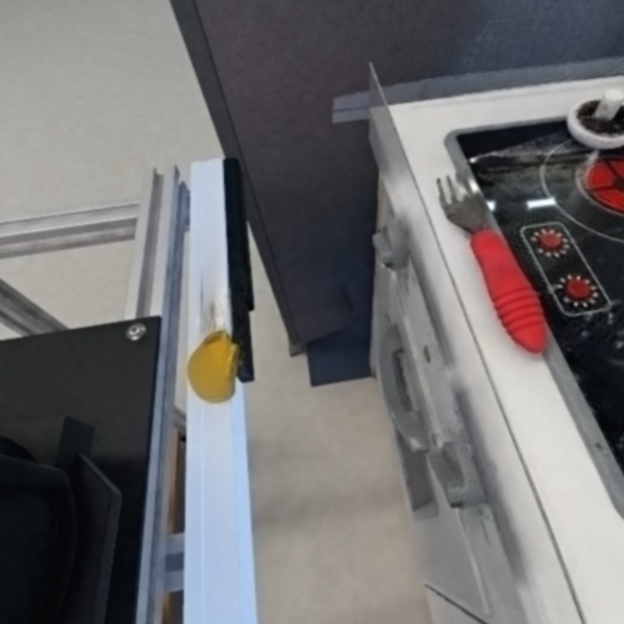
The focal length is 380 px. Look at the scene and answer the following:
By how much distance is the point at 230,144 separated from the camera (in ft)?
1.328

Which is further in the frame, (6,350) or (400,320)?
(400,320)

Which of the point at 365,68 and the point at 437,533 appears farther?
the point at 365,68

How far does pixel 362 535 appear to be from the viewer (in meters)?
0.617

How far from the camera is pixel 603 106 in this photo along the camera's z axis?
251 mm

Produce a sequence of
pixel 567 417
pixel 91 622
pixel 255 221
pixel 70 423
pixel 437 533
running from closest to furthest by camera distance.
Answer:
pixel 91 622
pixel 70 423
pixel 567 417
pixel 437 533
pixel 255 221

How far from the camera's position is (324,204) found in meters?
0.513

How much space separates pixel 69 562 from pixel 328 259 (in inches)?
20.86

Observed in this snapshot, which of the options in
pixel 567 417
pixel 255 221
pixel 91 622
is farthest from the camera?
pixel 255 221

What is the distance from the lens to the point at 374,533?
616mm

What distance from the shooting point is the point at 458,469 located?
8.34 inches

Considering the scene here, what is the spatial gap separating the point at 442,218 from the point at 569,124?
12.2cm

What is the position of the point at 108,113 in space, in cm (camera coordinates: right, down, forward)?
(-65.4, -64.8, 133.5)

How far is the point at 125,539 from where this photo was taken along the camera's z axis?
144 millimetres

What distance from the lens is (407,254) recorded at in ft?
1.007

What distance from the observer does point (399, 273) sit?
35.0cm

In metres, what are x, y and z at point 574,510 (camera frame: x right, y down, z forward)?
(0.117, 0.088, 0.158)

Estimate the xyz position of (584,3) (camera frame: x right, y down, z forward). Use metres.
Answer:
(0.297, -0.335, 0.397)

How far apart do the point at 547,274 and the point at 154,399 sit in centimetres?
22.1

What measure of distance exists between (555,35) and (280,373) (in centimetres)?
66.3

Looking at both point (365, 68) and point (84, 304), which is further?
point (84, 304)

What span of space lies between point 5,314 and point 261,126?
0.285 m

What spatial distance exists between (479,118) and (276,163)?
22.2cm
